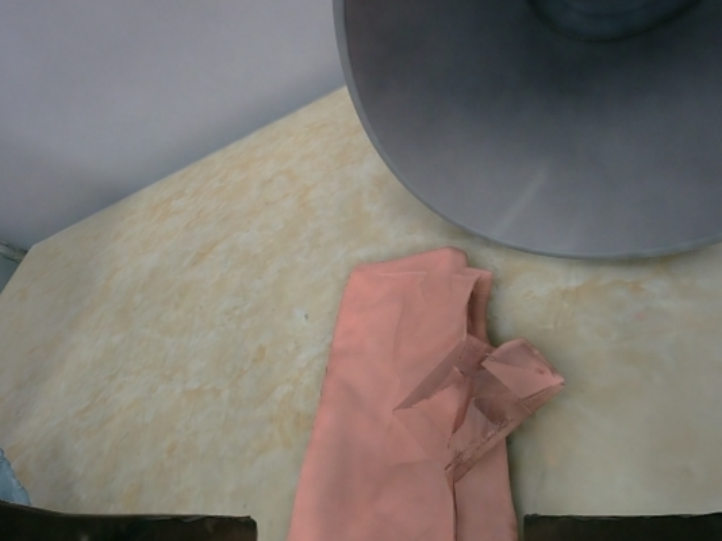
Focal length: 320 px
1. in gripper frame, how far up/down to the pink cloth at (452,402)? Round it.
1 inch down
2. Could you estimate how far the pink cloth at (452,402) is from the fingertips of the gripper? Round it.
5 inches
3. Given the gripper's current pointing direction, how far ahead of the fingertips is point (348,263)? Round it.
9 inches
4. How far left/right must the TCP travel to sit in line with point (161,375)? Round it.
10 inches left
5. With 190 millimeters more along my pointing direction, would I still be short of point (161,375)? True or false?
true
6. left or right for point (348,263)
left
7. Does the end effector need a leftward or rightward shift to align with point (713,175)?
right
